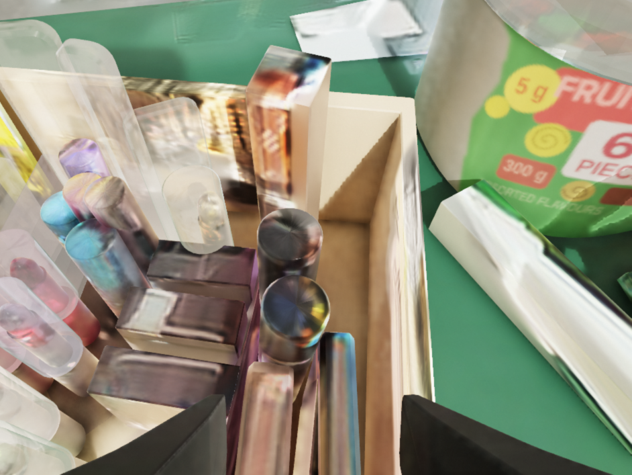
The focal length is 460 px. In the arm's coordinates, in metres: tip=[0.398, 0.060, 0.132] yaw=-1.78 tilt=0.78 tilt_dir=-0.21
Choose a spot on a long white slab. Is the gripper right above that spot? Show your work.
Long white slab: pixel (579, 334)
Where the gripper would land: (301, 469)
Offset right in the picture: about 0.122 m
Offset up in the picture: about 0.055 m
Picture right, in the arm's axes = (cos(yaw), sin(yaw)) = (cos(-1.78), sin(-1.78)) = (-0.208, -0.978)
Picture up, in the arm's axes = (-sin(yaw), cos(yaw)) = (0.978, -0.208)
Move = offset right * picture right + offset up * picture up = 0.122 * (-0.208, -0.978) + 0.055 * (0.978, -0.208) = (0.028, -0.131) m
Target = tip + move = (0.398, 0.060) + (0.028, -0.131) = (0.426, -0.071) m
Length of the move = sqrt(0.028^2 + (-0.131)^2) = 0.134 m
Lined up (within 0.02 m)? 0.134 >= 0.02, so no
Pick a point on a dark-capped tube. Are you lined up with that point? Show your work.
Dark-capped tube: pixel (304, 314)
Where the gripper would land: (301, 469)
Offset right in the picture: about 0.000 m
Offset up in the picture: about 0.031 m
Picture right, in the arm's axes = (cos(yaw), sin(yaw)) = (cos(-1.78), sin(-1.78)) = (-0.208, -0.978)
Picture up, in the arm's axes = (-sin(yaw), cos(yaw)) = (0.978, -0.208)
Move = offset right * picture right + offset up * picture up = 0.000 * (-0.208, -0.978) + 0.031 * (0.978, -0.208) = (0.030, -0.006) m
Target = tip + move = (0.398, 0.060) + (0.030, -0.006) = (0.428, 0.054) m
Length of the move = sqrt(0.030^2 + (-0.006)^2) = 0.031 m
Lined up (within 0.02 m)? 0.031 >= 0.02, so no
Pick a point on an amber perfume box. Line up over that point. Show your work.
Amber perfume box: pixel (300, 118)
Where the gripper would land: (301, 469)
Offset right in the picture: about -0.001 m
Offset up in the picture: about 0.093 m
Picture right, in the arm's axes = (cos(yaw), sin(yaw)) = (cos(-1.78), sin(-1.78)) = (-0.208, -0.978)
Picture up, in the arm's axes = (-sin(yaw), cos(yaw)) = (0.978, -0.208)
Move = offset right * picture right + offset up * picture up = -0.001 * (-0.208, -0.978) + 0.093 * (0.978, -0.208) = (0.091, -0.018) m
Target = tip + move = (0.398, 0.060) + (0.091, -0.018) = (0.489, 0.042) m
Length of the move = sqrt(0.091^2 + (-0.018)^2) = 0.093 m
Lined up before the move (within 0.02 m)? 0.093 >= 0.02, so no
